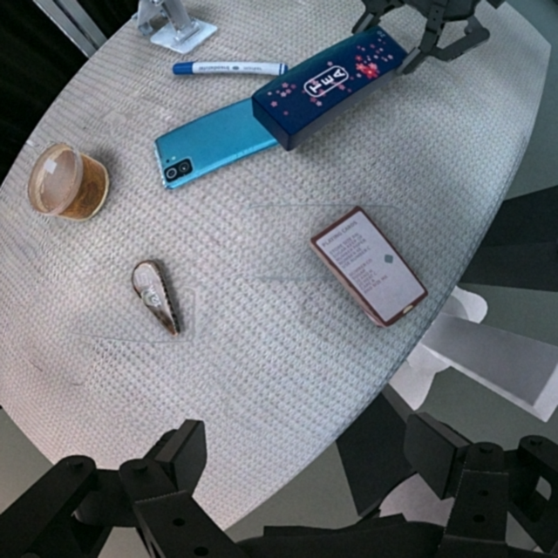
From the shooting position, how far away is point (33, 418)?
301mm

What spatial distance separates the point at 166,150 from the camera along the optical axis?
0.905ft

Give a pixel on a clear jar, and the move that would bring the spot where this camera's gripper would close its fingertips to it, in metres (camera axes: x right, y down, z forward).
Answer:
(85,201), offset (-0.220, -0.150, 0.142)

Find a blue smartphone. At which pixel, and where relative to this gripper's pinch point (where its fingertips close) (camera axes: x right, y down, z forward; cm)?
(225, 136), offset (-6.9, -21.8, 16.5)

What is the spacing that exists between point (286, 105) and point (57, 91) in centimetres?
42.2

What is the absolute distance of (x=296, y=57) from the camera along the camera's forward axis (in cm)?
27.8

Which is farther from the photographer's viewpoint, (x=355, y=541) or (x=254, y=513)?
(x=254, y=513)

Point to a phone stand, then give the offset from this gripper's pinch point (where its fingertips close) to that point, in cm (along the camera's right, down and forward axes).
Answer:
(187, 31), offset (-12.9, -38.5, 15.0)

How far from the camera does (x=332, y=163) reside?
0.930 ft

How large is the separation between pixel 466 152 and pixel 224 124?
29.3 cm

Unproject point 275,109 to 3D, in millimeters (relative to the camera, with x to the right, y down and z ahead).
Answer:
(-3, -133, 198)

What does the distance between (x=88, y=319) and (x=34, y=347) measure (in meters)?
0.126

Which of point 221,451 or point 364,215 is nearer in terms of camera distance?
point 364,215

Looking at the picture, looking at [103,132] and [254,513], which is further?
[254,513]

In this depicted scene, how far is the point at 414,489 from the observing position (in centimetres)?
27.3

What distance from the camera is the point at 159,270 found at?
0.276 m

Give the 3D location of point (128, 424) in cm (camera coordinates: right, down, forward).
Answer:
(-19.1, 18.4, 29.8)

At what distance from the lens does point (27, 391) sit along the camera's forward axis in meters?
0.299

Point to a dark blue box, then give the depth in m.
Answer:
(379,57), 0.201 m

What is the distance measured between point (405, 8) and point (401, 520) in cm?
55.0

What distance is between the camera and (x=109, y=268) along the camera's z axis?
0.290 metres
